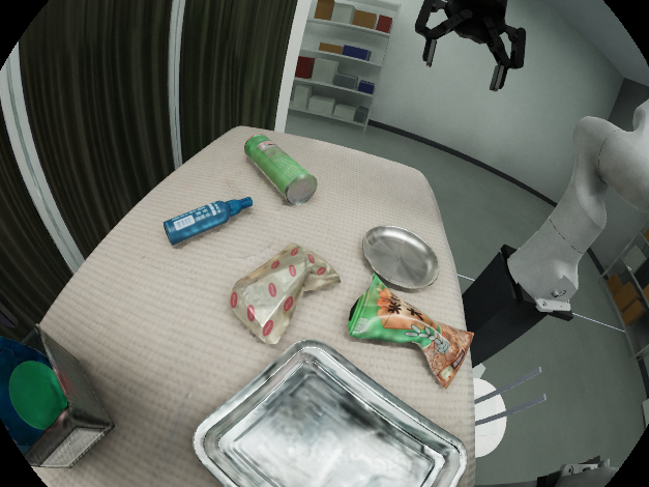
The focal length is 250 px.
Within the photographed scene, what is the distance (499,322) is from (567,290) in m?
0.181

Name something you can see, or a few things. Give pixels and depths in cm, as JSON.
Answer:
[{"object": "silver plate", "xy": [415, 262], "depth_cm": 41.6}, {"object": "open box", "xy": [97, 418], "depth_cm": 12.9}, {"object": "green chip can", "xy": [263, 147], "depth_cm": 48.8}, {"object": "wrapped snack", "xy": [258, 308], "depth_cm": 26.7}, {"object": "snack bag", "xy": [377, 304], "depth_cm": 29.8}, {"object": "blue bottle", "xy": [201, 221], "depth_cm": 34.7}]

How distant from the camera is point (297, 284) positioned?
299mm

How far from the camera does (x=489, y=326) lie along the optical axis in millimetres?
478

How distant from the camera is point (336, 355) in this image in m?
0.259

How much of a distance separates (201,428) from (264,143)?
0.500 metres

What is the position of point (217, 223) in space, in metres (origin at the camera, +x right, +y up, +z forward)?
(-0.165, 0.031, 0.369)

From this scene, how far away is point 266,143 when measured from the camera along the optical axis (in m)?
0.497

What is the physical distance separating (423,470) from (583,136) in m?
0.596

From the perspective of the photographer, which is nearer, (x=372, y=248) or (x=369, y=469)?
(x=369, y=469)

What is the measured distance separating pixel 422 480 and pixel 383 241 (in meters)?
0.369

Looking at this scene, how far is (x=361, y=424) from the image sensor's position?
0.723 ft

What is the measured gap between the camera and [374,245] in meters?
0.428

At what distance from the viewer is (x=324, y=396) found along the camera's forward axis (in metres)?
0.238

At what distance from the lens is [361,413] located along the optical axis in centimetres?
22.9

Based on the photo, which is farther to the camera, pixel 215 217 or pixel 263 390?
pixel 215 217

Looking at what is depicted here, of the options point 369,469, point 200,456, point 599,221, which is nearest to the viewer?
point 200,456

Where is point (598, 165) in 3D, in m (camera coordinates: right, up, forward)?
(0.485, 0.139, 0.244)
